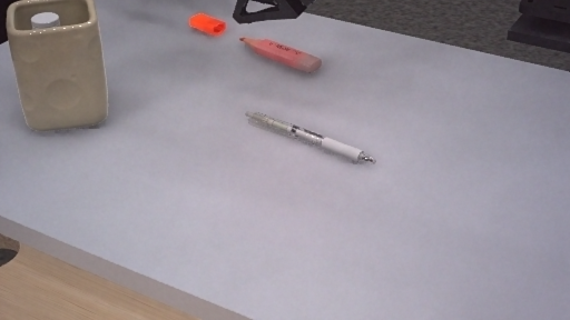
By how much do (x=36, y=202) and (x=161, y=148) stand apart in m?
0.13

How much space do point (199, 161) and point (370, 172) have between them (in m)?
0.15

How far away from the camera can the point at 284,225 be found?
69.7 centimetres

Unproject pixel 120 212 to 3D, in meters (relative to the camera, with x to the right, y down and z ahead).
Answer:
(-0.138, 0.044, 0.713)

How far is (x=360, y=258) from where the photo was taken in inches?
26.03

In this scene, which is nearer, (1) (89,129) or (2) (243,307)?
(2) (243,307)

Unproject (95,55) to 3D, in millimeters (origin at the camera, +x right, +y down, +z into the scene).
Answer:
(-177, -98, 792)

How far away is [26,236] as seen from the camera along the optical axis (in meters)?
0.71

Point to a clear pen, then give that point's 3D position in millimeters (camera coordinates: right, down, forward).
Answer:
(265, 122), at (-19, -36, 823)

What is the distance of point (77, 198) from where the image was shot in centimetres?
73.1

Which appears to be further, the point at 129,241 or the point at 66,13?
the point at 66,13

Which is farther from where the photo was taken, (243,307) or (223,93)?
(223,93)

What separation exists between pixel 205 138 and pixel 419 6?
6.316 feet

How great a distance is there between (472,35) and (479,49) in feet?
0.30

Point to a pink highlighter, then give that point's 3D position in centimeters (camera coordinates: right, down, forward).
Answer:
(281, 53), at (-0.4, -11.7, 93.6)

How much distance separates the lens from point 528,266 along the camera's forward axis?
652mm

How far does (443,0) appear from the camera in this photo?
2651 millimetres

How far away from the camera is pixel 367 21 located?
2529 millimetres

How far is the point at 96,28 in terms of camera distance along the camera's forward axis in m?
0.78
